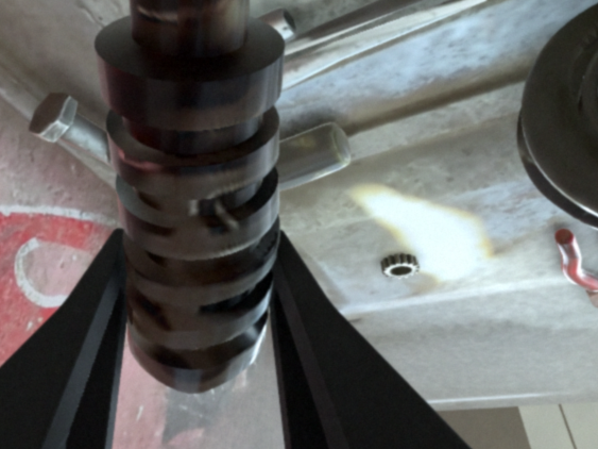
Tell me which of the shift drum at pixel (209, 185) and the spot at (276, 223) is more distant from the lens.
spot at (276, 223)
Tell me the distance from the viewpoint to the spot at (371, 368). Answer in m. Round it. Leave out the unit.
0.09
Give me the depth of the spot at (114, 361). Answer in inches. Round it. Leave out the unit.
5
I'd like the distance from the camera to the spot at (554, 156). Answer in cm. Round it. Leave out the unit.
26
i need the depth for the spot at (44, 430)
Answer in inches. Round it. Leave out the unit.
3
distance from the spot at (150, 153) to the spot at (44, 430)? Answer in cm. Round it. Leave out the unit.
5
